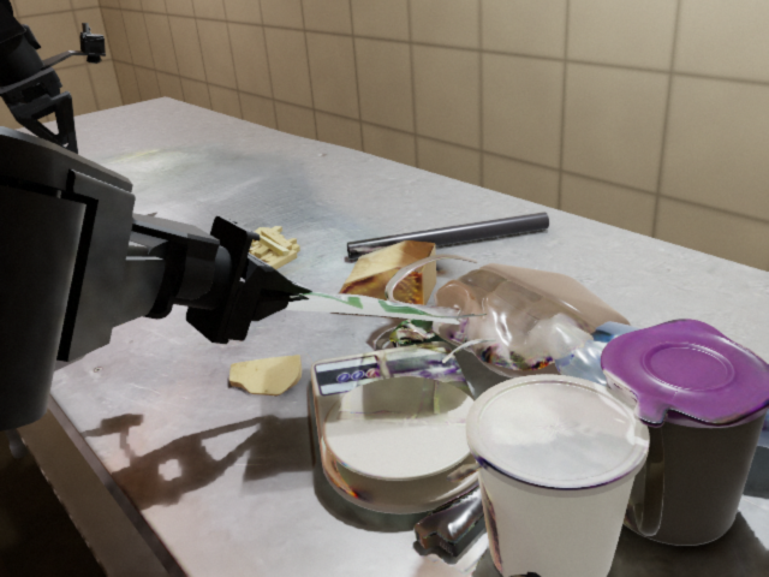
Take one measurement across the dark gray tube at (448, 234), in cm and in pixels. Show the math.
Physical span ~ 30.2 cm
Edge pixels: (347, 251), (549, 219)
Apparent span = sqrt((549 - 347)**2 + (251 - 219)**2) = 205 px
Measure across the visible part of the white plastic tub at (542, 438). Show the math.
Physical span ~ 10.5 cm
Edge pixels: (472, 454), (626, 505)
Apparent span = sqrt((626 - 472)**2 + (505 - 454)**2) = 162 px
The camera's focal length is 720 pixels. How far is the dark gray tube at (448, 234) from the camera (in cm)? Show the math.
Distance from the camera = focal length * physical span / apparent span = 720 * 30.2 / 205 = 106.1 cm
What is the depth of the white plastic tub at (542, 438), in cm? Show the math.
Distance from the camera = focal length * physical span / apparent span = 720 * 10.5 / 162 = 46.7 cm
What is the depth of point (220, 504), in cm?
61.5
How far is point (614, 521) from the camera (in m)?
0.474
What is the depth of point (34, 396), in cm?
26.8
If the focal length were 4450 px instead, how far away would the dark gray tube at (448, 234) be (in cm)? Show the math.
Distance from the camera = focal length * physical span / apparent span = 4450 * 30.2 / 205 = 655.6 cm
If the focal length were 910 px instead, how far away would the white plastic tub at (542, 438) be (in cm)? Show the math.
Distance from the camera = focal length * physical span / apparent span = 910 * 10.5 / 162 = 59.0 cm
